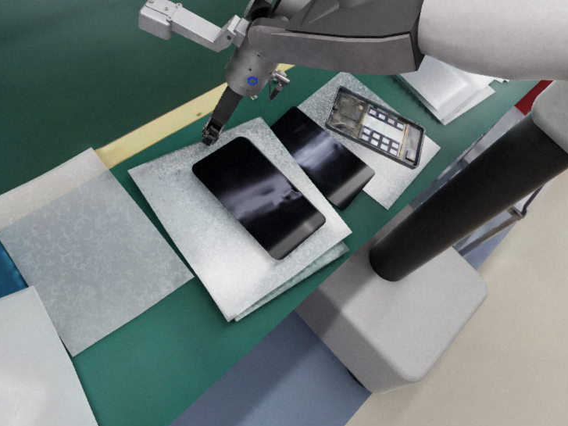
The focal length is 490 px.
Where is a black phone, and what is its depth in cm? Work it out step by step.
Location: (238, 178)
Edge pixels: (217, 150), (303, 241)
Apparent size = sqrt((303 - 217)^2 + (241 - 150)^2) = 125 px
True size ≈ 19.7 cm
Depth = focal length * true size / apparent size = 490 * 19.7 / 125 = 77.2 cm
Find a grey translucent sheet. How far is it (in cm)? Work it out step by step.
Location: (78, 229)
Edge pixels: (42, 174), (134, 318)
Apparent size = sqrt((134 - 42)^2 + (318 - 174)^2) = 171 px
True size ≈ 25.5 cm
Depth = focal length * true size / apparent size = 490 * 25.5 / 171 = 73.1 cm
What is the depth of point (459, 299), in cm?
146.9
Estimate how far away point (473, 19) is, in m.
0.41
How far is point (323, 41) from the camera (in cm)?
48.8
